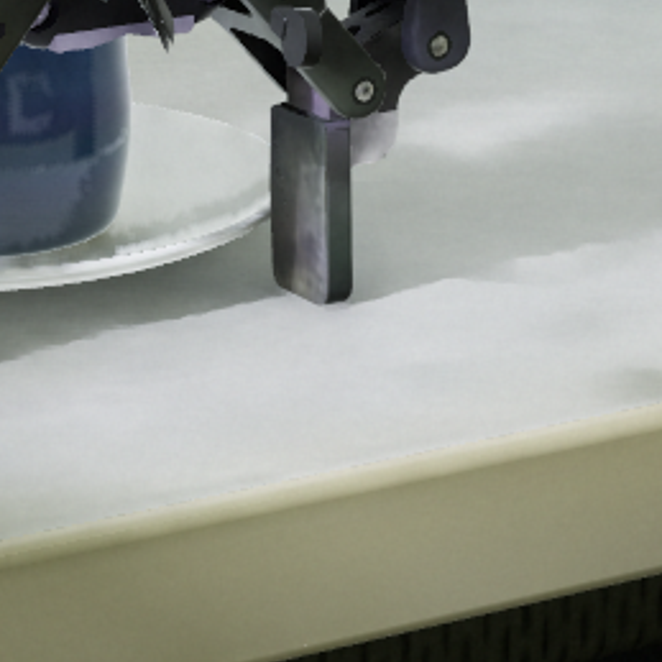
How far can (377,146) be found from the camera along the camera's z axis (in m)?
0.891

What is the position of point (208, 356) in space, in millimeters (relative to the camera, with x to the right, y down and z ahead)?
(-24, 5, 862)

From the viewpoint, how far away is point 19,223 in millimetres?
895

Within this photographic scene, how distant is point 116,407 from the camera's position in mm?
832

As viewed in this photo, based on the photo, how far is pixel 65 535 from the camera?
766 mm

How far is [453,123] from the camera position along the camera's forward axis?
103.2 cm

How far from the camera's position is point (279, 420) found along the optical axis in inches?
32.47

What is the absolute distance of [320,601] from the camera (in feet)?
2.610

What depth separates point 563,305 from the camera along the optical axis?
2.932ft

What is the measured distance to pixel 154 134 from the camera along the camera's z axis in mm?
975

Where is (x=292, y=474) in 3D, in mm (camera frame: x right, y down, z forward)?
(-7, 25, 796)
